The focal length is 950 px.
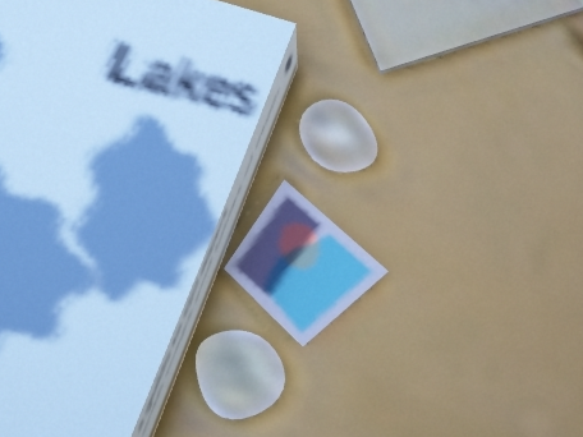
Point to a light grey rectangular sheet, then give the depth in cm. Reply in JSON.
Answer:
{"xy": [418, 15], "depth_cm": 50.7}

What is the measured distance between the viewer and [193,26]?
1.535ft

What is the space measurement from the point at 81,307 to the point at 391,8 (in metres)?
0.23

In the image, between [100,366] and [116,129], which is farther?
[116,129]

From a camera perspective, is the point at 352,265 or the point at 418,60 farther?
the point at 418,60

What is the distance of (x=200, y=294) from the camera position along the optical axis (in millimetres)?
427

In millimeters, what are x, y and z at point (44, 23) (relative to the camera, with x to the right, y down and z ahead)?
(-123, -97, 472)

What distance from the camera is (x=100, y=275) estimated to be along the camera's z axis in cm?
41.0

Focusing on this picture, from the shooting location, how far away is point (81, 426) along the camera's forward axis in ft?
1.25

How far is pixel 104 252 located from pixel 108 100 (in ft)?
0.26

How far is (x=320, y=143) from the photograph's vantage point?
1.566 ft

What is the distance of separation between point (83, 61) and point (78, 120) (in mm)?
34

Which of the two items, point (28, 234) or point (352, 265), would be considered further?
point (352, 265)

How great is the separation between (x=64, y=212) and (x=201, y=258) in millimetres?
67

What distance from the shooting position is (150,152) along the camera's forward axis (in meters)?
0.44

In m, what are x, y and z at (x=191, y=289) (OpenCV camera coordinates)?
(-0.043, 0.030, 0.408)

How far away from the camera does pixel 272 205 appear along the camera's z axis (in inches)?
18.22

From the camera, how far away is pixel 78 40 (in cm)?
46.6
